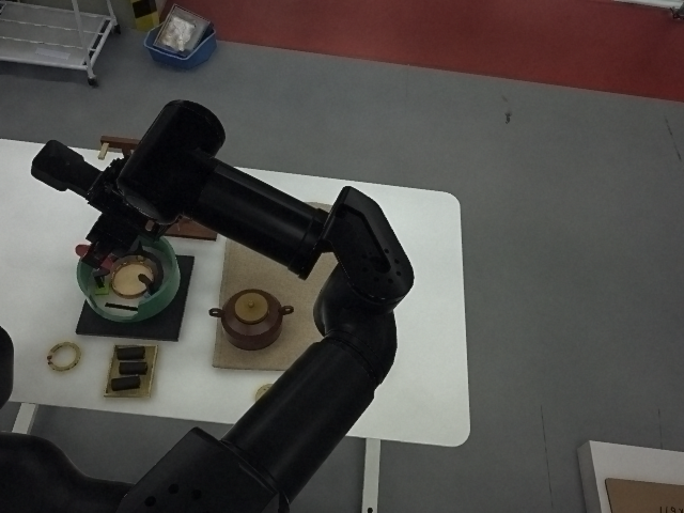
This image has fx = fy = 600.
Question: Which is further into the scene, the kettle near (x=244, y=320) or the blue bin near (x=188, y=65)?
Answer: blue bin

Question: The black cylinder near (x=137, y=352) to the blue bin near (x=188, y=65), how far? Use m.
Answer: 1.96

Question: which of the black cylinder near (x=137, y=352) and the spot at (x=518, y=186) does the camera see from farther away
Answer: spot at (x=518, y=186)

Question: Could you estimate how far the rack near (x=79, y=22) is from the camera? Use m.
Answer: 2.40

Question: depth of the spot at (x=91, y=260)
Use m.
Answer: 0.88

